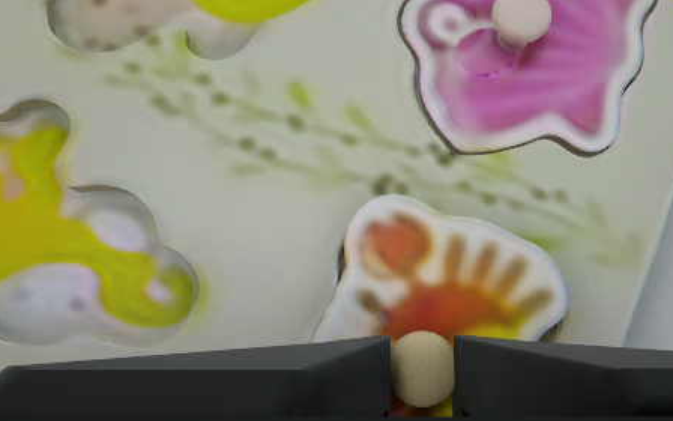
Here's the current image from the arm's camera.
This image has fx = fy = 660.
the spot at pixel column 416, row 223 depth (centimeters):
12
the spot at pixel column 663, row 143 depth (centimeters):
13
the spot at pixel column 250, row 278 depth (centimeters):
13
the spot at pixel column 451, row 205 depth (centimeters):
13
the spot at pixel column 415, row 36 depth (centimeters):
14
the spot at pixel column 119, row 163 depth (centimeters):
14
